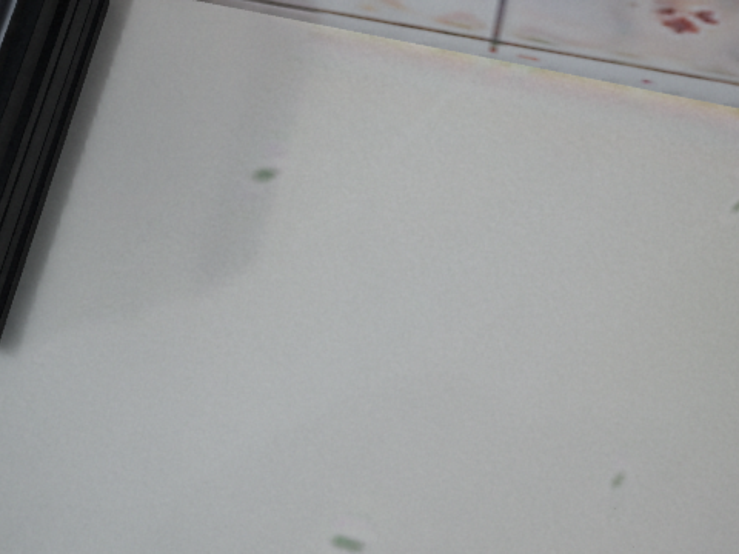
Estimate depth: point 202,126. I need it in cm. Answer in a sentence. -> I'd estimate 71.6cm.
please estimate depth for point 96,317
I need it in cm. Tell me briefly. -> Around 67.2cm.
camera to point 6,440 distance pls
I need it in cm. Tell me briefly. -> 64.6cm from the camera.
